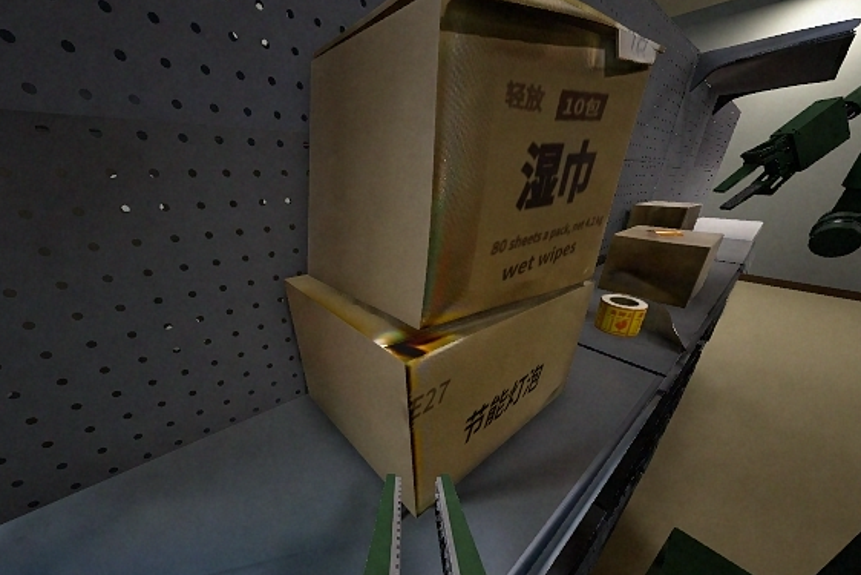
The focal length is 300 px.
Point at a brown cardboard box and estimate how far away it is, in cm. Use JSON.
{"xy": [457, 203], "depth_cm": 17.6}
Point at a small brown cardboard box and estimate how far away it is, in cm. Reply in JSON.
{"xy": [650, 270], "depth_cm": 64.8}
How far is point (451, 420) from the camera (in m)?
0.225
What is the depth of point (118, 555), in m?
0.213
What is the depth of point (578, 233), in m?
0.263
